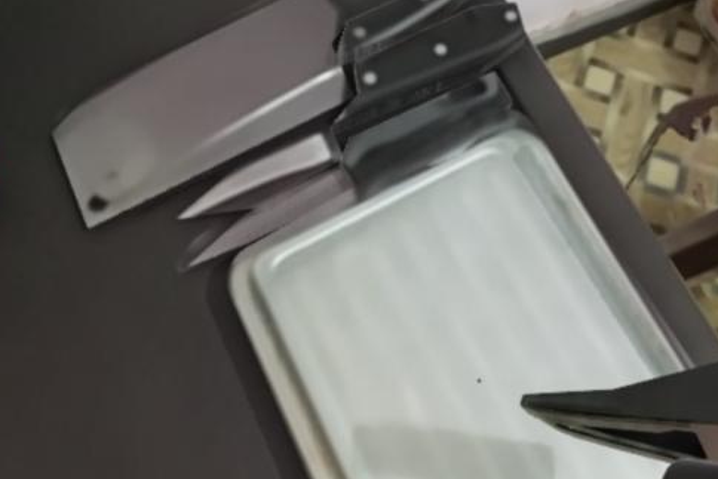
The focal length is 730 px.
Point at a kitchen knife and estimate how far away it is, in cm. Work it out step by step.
Position in the image: (383, 144)
Endpoints: (230, 227), (502, 84)
Span in pixels = √((502 − 230)² + (227 − 84)²) = 307 px
Real span ≈ 15.3 cm
Distance = focal length × real span ÷ span in pixels = 730 × 15.3 ÷ 307 = 36.4 cm
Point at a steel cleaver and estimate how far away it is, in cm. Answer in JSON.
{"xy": [178, 92], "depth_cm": 36.6}
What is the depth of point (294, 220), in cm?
34.7
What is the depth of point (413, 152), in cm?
35.2
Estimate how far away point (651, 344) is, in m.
0.328
